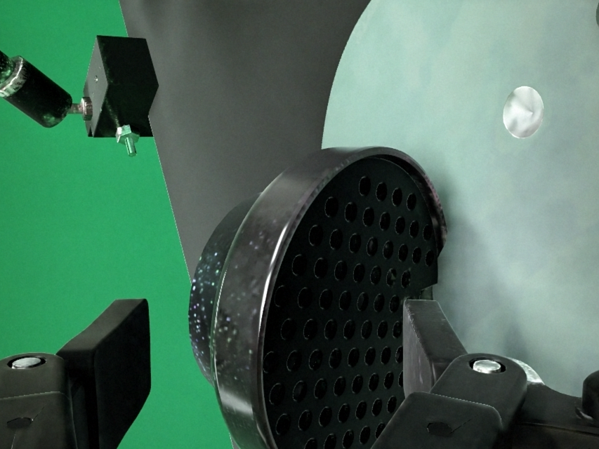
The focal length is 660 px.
Point <298, 102> sits deeper in the scene than point <314, 184>, by 17 cm.
The camera sees point <586, 404> at a depth of 9 cm.
The distance from the camera to point <439, 339> is 12 cm.
Point <255, 54> has a depth from the camera of 35 cm.
Of point <522, 445> and point <234, 332>, the more remote from the camera is point <234, 332>.
